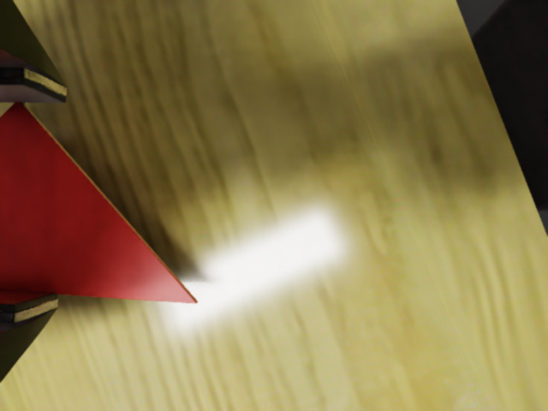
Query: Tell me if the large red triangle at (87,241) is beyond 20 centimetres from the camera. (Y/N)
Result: N.
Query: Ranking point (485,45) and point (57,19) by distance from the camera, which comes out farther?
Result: Looks like point (485,45).
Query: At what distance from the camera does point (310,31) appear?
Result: It's 17.1 centimetres away.
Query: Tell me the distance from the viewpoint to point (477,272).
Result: 16.5 centimetres.
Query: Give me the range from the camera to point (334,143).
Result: Roughly 17.0 centimetres from the viewpoint.
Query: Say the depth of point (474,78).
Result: I'd estimate 16.6 centimetres.
